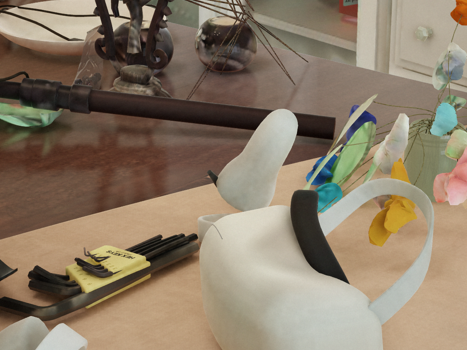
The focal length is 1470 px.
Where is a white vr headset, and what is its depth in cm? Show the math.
Position in the image: (273, 302)
Edge pixels: (204, 311), (423, 280)
Size in the image = √((423 - 204)² + (311 - 280)²) = 221 px
True size ≈ 16.1 cm
Distance from the camera = focal length · true size / size in the image = 1470 · 16.1 / 221 = 107.1 cm
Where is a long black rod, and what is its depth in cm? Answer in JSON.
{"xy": [213, 113], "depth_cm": 154.9}
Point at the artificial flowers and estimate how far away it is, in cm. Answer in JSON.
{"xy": [453, 162], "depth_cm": 136.1}
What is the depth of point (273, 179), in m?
1.265
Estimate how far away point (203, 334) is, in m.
1.115
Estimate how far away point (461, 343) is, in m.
1.106
